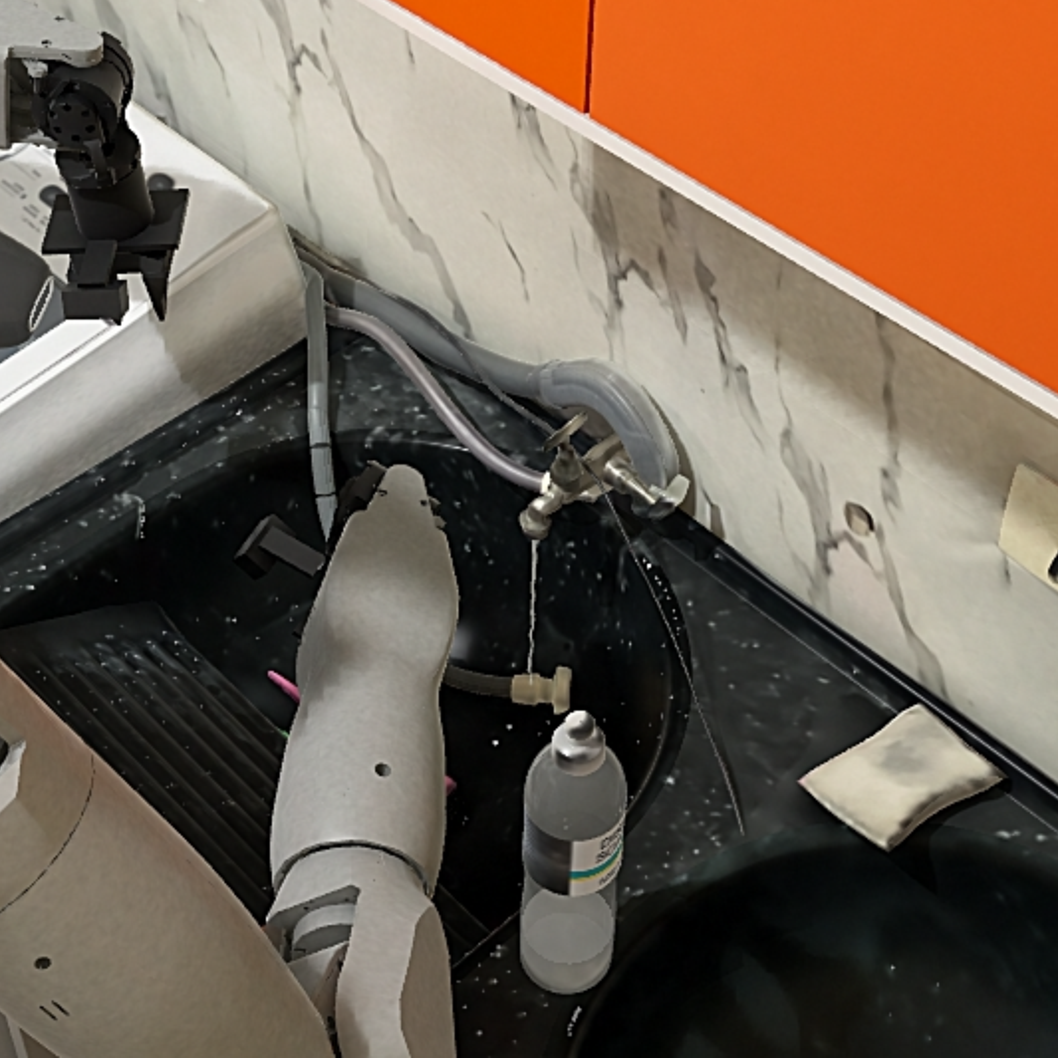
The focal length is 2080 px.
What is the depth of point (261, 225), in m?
1.78
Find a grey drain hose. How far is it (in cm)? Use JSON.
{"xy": [620, 388], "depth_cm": 163.3}
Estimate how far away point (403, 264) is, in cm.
183.8
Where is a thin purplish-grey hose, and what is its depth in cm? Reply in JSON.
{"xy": [405, 362], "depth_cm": 176.8}
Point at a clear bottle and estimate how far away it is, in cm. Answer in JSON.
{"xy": [570, 826], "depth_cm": 127.2}
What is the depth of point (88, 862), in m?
0.94
